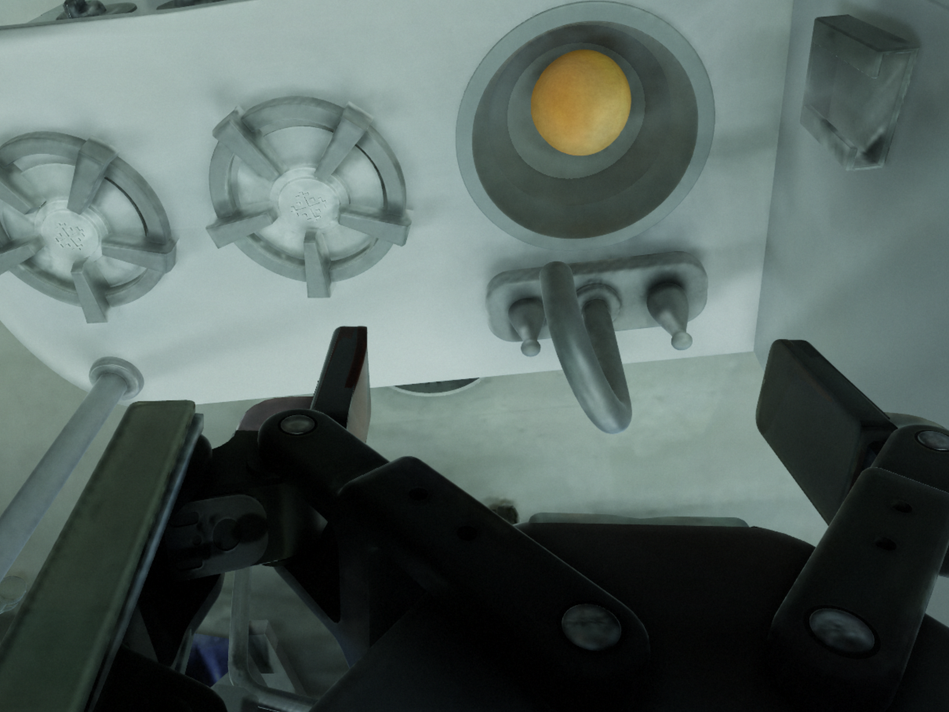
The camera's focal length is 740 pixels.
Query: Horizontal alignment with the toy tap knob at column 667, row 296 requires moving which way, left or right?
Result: right
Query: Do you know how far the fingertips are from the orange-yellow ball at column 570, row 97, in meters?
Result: about 0.320 m
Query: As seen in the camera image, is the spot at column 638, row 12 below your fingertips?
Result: no
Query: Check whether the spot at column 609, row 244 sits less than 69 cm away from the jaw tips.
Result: yes
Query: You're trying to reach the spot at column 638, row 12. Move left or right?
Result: right
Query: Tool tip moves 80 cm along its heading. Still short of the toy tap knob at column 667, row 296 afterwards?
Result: no
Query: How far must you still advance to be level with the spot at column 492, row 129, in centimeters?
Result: about 36.4 cm
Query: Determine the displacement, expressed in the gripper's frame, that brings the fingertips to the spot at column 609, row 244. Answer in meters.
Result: right by 0.091 m, then down by 0.084 m, then forward by 0.340 m
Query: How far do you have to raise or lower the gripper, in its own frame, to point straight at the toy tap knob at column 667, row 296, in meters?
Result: down by 0.112 m
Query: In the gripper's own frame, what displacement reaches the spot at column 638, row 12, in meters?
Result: right by 0.087 m, then up by 0.066 m, then forward by 0.307 m
